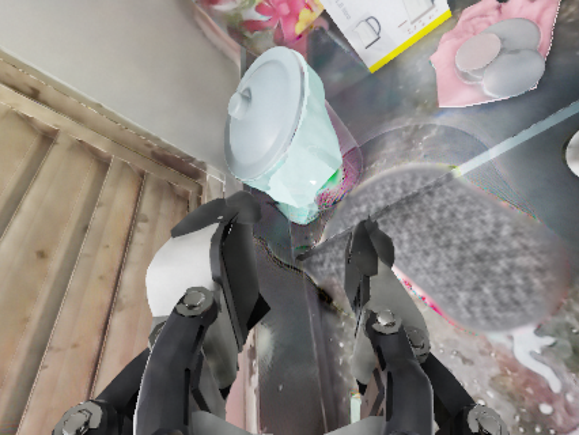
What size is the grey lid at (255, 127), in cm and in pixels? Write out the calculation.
Physical span ≈ 18.2 cm
Endpoints: (233, 173), (294, 51)
Apparent span = √((294 - 233)² + (173 - 51)²) = 136 px
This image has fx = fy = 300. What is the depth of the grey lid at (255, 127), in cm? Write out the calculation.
Distance = focal length · physical span / apparent span = 300 · 18.2 / 136 = 40.1 cm
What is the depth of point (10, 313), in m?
0.253
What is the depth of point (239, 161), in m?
0.434
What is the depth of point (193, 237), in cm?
8.6
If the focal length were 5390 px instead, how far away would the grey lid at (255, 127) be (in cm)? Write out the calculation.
Distance = focal length · physical span / apparent span = 5390 · 18.2 / 136 = 721.3 cm
